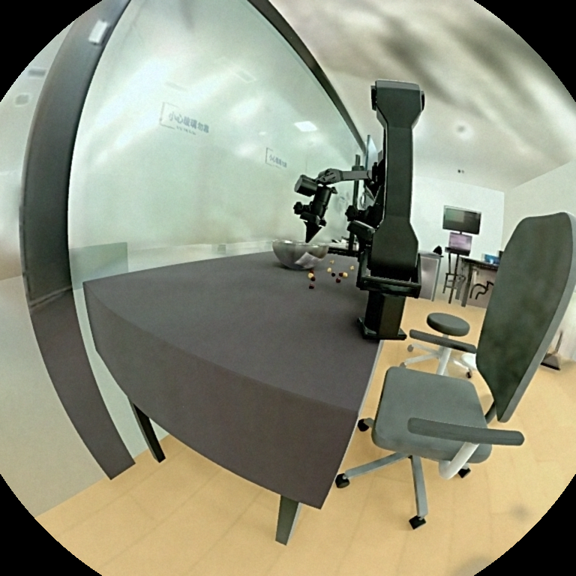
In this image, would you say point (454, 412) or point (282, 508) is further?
point (454, 412)

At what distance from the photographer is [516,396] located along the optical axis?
35.0 cm

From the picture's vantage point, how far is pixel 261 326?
337 mm

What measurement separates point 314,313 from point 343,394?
215mm

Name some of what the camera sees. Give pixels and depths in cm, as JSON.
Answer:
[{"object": "steel bowl", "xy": [303, 253], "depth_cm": 74.7}, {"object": "office chair", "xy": [416, 410], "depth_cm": 62.1}, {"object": "stool", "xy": [437, 322], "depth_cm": 135.9}]

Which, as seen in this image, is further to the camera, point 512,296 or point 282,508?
point 512,296

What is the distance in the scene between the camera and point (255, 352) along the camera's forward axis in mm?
265

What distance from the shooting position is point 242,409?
23.4cm

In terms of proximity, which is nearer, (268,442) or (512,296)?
(268,442)

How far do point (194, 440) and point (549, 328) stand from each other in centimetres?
75.1

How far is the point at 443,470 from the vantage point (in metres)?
0.404

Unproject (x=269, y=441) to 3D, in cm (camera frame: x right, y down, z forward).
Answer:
(-2.1, 17.5, 23.0)

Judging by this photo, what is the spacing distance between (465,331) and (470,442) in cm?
120.7

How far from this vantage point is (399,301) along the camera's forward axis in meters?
0.291

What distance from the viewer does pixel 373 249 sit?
30.9 centimetres

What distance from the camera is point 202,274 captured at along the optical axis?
2.118 feet

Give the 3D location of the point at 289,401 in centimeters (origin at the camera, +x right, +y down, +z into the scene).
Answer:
(0.2, 10.6, 20.3)

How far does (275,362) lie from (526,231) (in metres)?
0.891
